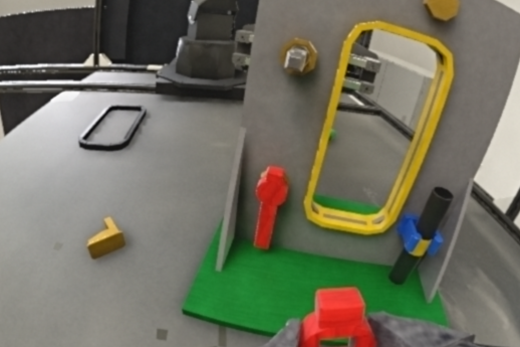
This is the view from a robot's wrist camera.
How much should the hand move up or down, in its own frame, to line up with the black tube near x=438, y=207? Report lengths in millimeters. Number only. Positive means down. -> -4
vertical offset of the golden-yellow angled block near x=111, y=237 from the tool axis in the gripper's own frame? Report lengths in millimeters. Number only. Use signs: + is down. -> 27
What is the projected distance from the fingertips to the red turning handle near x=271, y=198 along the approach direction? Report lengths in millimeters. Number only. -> 123
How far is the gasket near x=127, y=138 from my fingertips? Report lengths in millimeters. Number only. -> 354
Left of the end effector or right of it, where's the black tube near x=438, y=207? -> right
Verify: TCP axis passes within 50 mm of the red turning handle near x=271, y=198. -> Yes
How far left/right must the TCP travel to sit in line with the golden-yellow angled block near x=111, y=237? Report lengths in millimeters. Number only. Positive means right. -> -148
